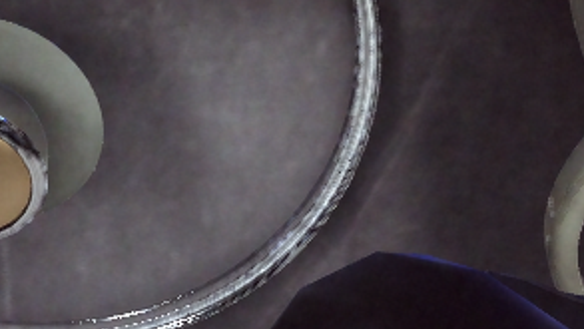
Question: Give me the range from the camera to the spot at pixel (50,74). Give it in m. Answer in a sentence.
Answer: Seen from the camera, the spot at pixel (50,74) lies at a depth of 0.29 metres.

Question: So how far away from us is the spot at pixel (34,152) in this picture in m? Answer in a sentence.
Answer: Measured from the camera, the spot at pixel (34,152) is 0.27 metres away.

Question: What depth would a depth sensor at the camera report for the spot at pixel (44,86) in m? Answer in a sentence.
Answer: The distance between the lens and the spot at pixel (44,86) is 0.29 metres.

Question: whether the spot at pixel (68,170) is farther from the viewer than the spot at pixel (373,182)
Answer: No.

Question: What's the distance to the spot at pixel (389,208) from the camera position in m? Answer in a sentence.
Answer: In camera coordinates, the spot at pixel (389,208) has a depth of 0.37 metres.

